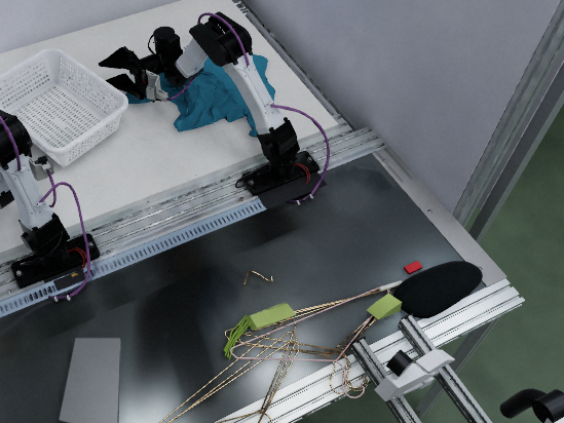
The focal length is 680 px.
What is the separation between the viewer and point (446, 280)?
157.6 centimetres

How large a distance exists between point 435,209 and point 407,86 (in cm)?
31.6

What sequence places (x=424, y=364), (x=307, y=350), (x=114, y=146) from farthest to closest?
1. (x=114, y=146)
2. (x=307, y=350)
3. (x=424, y=364)

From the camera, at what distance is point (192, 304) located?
1525 millimetres

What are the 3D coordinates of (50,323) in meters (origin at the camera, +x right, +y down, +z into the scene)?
(-0.509, 0.248, 1.457)

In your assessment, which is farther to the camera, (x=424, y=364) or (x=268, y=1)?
(x=268, y=1)

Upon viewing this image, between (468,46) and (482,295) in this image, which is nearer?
(468,46)

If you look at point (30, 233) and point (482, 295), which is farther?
point (482, 295)

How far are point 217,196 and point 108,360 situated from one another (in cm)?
51.1

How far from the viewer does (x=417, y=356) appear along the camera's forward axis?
152.6cm

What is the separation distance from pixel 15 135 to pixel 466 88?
96.2cm

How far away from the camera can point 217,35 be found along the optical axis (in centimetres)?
157.4

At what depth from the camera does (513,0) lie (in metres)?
1.325

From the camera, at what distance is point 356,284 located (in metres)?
1.604

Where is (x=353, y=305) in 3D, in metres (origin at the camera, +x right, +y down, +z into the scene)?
(0.158, 0.210, 1.571)

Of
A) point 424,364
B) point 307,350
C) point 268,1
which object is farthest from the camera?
point 268,1

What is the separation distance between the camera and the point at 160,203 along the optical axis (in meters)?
1.719

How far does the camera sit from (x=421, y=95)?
167.2cm

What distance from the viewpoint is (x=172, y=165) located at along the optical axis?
1764mm

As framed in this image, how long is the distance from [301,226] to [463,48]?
55.0 centimetres

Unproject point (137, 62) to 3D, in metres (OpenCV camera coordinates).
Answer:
(-0.389, -0.402, 1.773)

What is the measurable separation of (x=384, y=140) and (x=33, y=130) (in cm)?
96.1

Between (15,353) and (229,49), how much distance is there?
0.831m
